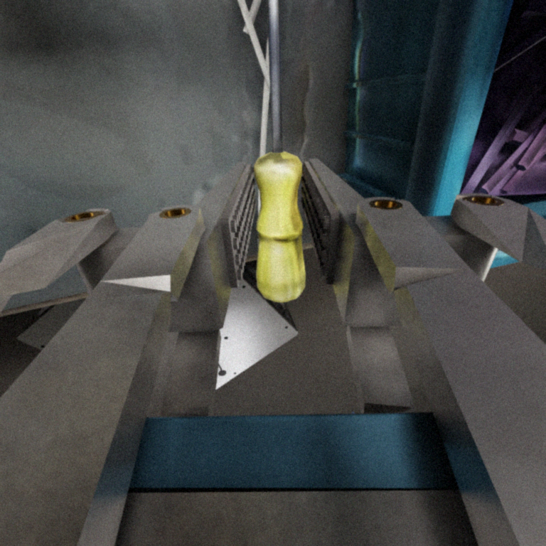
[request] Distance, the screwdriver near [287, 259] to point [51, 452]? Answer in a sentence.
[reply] The distance separating the screwdriver near [287, 259] and point [51, 452] is roughly 12.0 cm.
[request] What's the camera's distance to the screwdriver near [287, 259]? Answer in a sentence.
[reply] The photo places the screwdriver near [287, 259] at a depth of 13.3 cm.
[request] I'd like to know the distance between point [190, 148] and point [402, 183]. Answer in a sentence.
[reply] The real-world distance between point [190, 148] and point [402, 183] is approximately 12.0 cm.
